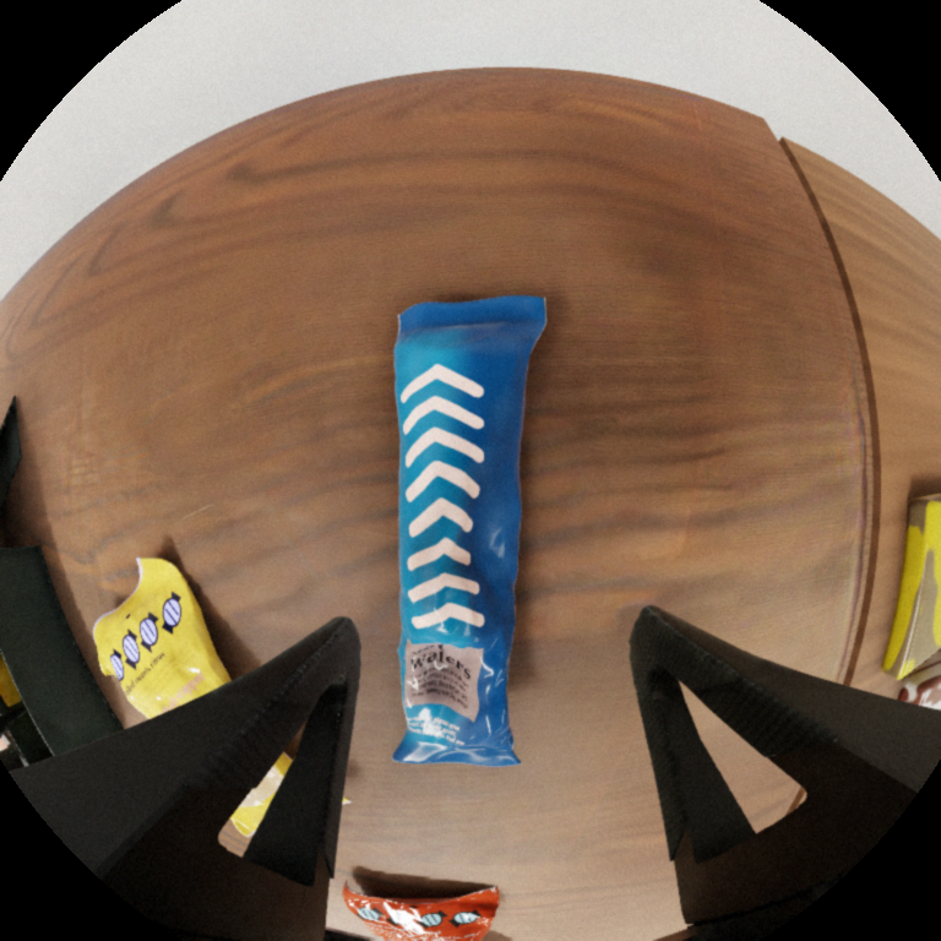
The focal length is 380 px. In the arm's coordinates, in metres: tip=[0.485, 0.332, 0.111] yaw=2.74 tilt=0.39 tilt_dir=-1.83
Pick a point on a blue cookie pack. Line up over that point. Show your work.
Blue cookie pack: at (444, 507)
Going straight down, the gripper lands at: (499, 587)
Offset right in the image ≈ -0.017 m
Offset up in the image ≈ 0.029 m
Image right, in the arm's axes = (cos(yaw), sin(yaw)) = (cos(2.74), sin(2.74)) = (-0.920, 0.391)
Image up, in the arm's axes = (-sin(yaw), cos(yaw)) = (-0.391, -0.920)
Move = offset right * image right + offset up * image up = -0.017 * (-0.920, 0.391) + 0.029 * (-0.391, -0.920) = (0.004, -0.033) m
Target = tip + move = (0.485, 0.332) + (0.004, -0.033) = (0.489, 0.299) m
Distance to move = sqrt(0.004^2 + (-0.033)^2) = 0.033 m
Already lined up (within 0.02 m)? 0.033 >= 0.02, so no
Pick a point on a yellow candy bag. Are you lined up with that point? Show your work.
Yellow candy bag: at (150, 635)
Going straight down, the gripper lands at: (499, 587)
Offset right in the image ≈ -0.186 m
Offset up in the image ≈ -0.050 m
Image right, in the arm's axes = (cos(yaw), sin(yaw)) = (cos(2.74), sin(2.74)) = (-0.920, 0.391)
Image up, in the arm's axes = (-sin(yaw), cos(yaw)) = (-0.391, -0.920)
Move = offset right * image right + offset up * image up = -0.186 * (-0.920, 0.391) + (-0.050) * (-0.391, -0.920) = (0.191, -0.027) m
Target = tip + move = (0.485, 0.332) + (0.191, -0.027) = (0.676, 0.305) m
Distance to move = sqrt(0.191^2 + (-0.027)^2) = 0.193 m
Lined up (within 0.02 m)? 0.193 >= 0.02, so no
